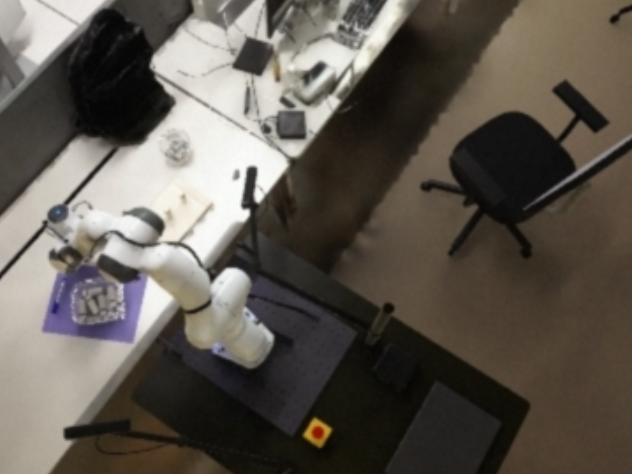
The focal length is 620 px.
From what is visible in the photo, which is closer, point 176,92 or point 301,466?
point 301,466

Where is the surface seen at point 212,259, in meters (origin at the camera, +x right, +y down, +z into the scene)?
(-0.386, 0.085, 2.318)

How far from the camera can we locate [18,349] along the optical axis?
2.164 meters

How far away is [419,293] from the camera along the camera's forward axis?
3.039m

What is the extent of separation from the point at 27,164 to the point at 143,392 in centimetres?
96.0

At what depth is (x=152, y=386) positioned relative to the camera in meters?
2.117

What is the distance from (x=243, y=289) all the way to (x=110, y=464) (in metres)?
1.396

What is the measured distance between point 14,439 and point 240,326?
2.796 ft

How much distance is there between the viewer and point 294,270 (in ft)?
7.452

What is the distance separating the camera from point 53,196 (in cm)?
237.7

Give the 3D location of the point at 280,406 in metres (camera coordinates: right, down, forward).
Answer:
(-0.118, 0.565, 2.095)

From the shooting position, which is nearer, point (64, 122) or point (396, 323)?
point (396, 323)

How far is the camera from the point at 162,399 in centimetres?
210.5

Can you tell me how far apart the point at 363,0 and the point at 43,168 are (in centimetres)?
152.7

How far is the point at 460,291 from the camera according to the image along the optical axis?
3.049 metres

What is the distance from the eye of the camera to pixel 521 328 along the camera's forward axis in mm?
2994

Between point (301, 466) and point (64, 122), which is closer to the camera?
point (301, 466)
